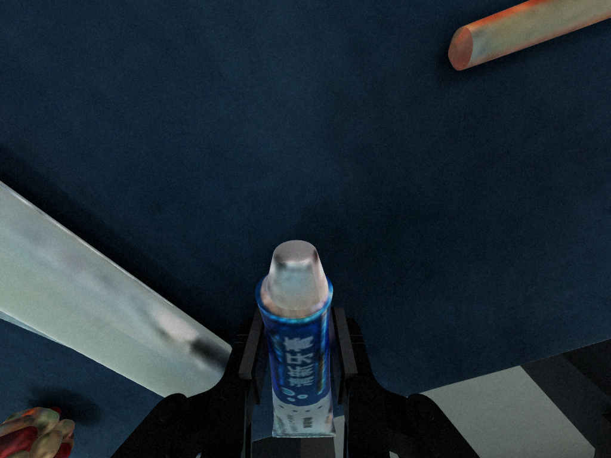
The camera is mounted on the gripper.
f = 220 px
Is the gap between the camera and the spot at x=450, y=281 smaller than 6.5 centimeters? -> no
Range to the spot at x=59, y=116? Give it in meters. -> Looks like 0.104 meters.
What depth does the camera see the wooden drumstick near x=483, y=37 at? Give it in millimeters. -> It's about 81 millimeters away.
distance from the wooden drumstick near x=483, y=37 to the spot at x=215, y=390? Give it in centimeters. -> Around 16.2 centimeters.
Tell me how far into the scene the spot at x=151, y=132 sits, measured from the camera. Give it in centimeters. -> 10.7 centimeters or so.
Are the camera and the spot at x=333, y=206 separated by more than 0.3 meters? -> no
